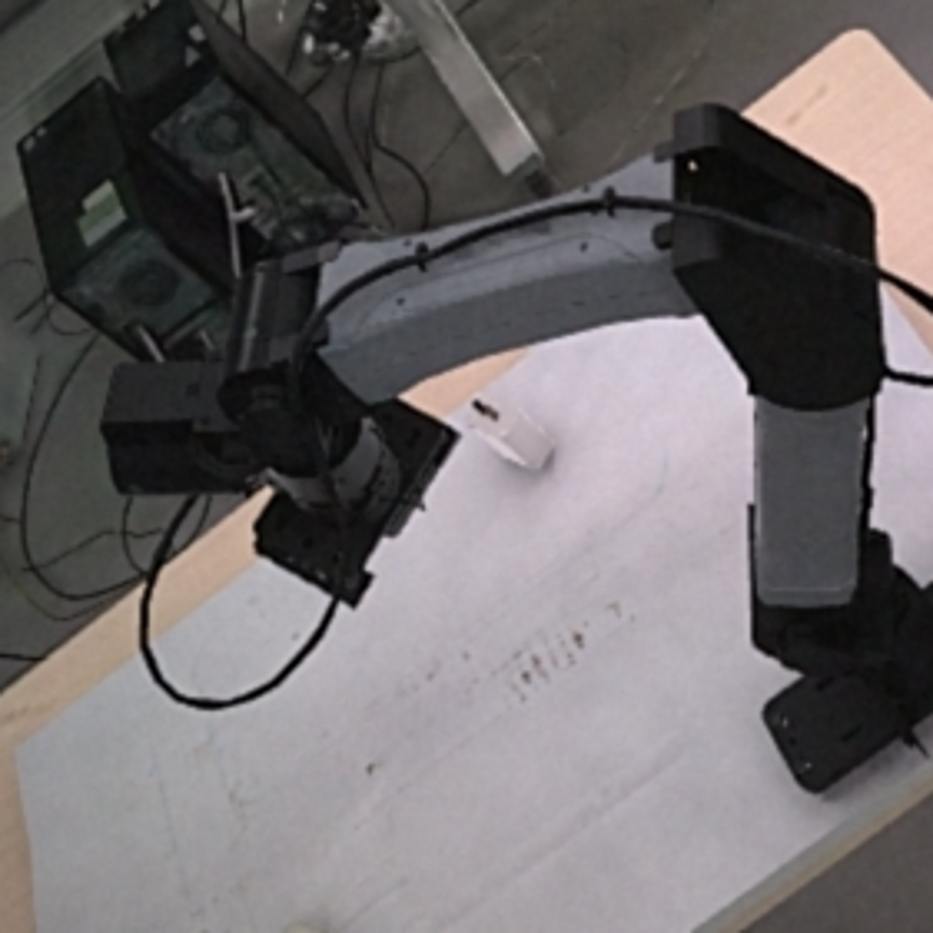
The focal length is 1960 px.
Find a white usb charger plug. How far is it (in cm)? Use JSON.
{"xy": [499, 423], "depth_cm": 143.5}
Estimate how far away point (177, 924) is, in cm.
139.9
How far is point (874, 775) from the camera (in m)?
1.171
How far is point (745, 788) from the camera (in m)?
1.214
